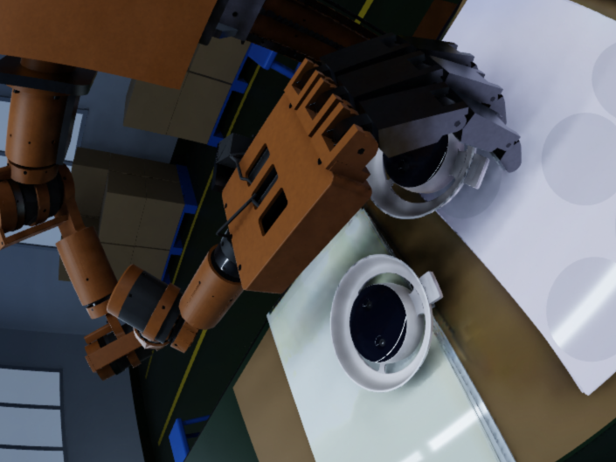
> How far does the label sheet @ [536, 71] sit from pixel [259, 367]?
Around 62.0 centimeters.
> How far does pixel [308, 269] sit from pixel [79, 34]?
Around 45.6 centimeters.
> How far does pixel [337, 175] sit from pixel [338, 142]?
Around 2.1 centimeters.
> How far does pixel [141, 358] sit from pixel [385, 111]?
Around 61.5 centimeters.
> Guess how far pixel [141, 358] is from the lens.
Around 61.5 centimeters.
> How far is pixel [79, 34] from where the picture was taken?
Around 35.9 centimeters.
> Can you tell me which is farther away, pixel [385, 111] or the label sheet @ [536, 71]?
The label sheet @ [536, 71].
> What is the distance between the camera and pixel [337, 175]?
Around 22.8 centimeters.
